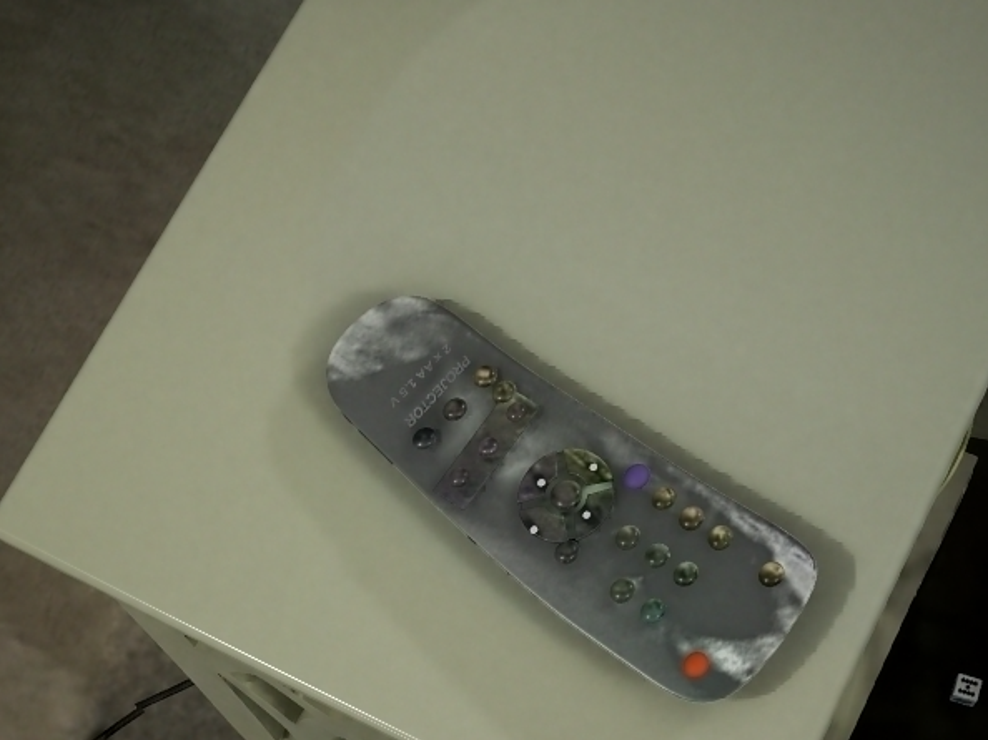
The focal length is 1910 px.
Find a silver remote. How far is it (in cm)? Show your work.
Location: (631, 561)
Endpoints: (331, 352), (778, 646)
Size in the image = sqrt((778 - 331)**2 + (646 - 352)**2) = 535 px
Physical size ~ 16.0 cm
Distance from the camera = focal length * physical size / size in the image = 1910 * 16.0 / 535 = 57.1 cm
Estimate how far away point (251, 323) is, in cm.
60.5
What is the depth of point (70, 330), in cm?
188.4
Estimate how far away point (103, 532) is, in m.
0.59
